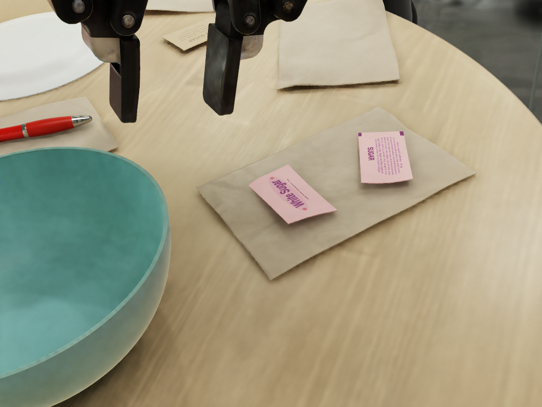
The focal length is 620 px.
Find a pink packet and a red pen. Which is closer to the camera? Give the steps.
Pink packet: pixel (389, 156), depth: about 43.8 cm
Red pen: pixel (62, 123), depth: about 50.5 cm
Depths: 43.8 < 50.5
Closer: pink packet
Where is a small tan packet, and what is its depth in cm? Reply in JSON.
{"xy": [200, 31], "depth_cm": 62.6}
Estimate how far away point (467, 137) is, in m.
0.460
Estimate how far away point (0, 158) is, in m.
0.377
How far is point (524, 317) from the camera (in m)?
0.335
